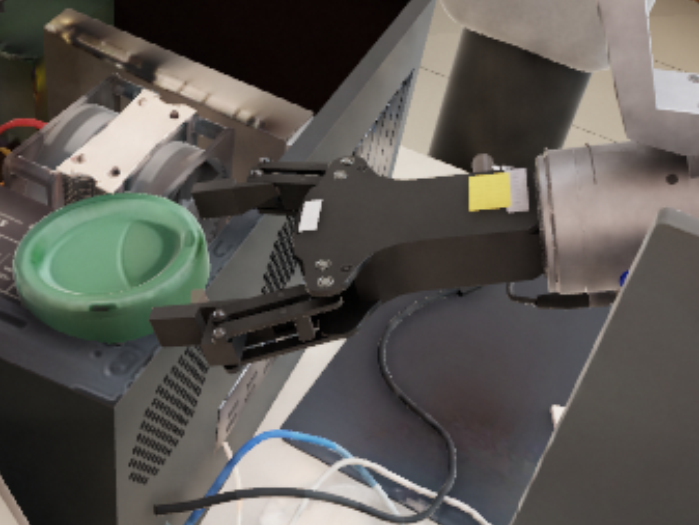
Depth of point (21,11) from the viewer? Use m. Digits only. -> 0.704
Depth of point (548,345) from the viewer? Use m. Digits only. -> 0.715
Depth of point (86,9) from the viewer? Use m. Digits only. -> 0.721
